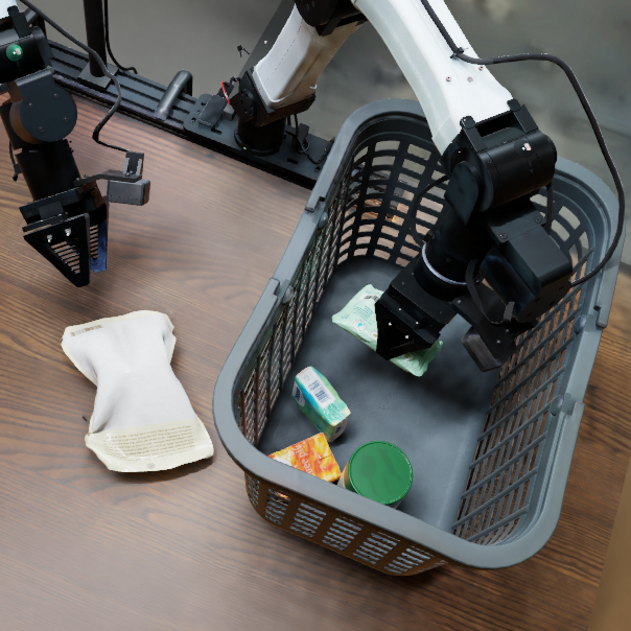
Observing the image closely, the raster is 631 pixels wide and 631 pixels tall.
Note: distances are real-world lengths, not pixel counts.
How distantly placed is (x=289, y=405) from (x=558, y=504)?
36.6cm

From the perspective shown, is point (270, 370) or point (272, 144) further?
point (272, 144)

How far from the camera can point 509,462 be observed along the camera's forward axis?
0.875 m

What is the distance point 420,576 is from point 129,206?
0.578m

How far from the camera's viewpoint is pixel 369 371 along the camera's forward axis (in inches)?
41.86

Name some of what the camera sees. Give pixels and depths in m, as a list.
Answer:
- gray plastic basket (382, 391): 1.054 m
- small teal pack (311, 384): 0.990 m

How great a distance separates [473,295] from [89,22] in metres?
0.641

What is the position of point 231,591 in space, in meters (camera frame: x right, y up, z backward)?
(-0.088, -0.289, -0.951)

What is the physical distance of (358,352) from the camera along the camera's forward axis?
1073 mm

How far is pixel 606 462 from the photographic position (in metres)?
1.082

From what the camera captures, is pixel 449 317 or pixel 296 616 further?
pixel 296 616

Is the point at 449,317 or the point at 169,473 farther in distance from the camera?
the point at 169,473

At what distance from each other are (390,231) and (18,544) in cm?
59.5

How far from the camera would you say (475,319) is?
0.855m

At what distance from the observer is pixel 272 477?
2.370 ft

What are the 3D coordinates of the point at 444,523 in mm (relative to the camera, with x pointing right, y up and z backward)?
(140, -226, -987)

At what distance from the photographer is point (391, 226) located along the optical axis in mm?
1067

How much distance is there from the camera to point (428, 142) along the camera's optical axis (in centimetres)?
94.8
